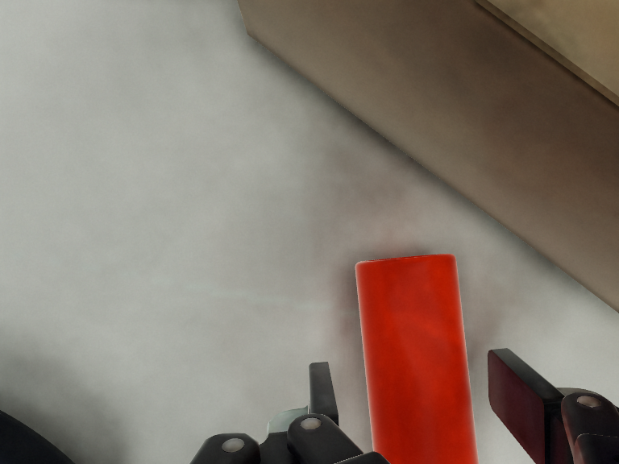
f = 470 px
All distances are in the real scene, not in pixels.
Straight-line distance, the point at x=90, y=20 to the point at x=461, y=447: 22 centimetres.
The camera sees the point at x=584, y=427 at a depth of 10 centimetres.
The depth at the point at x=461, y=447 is 15 centimetres.
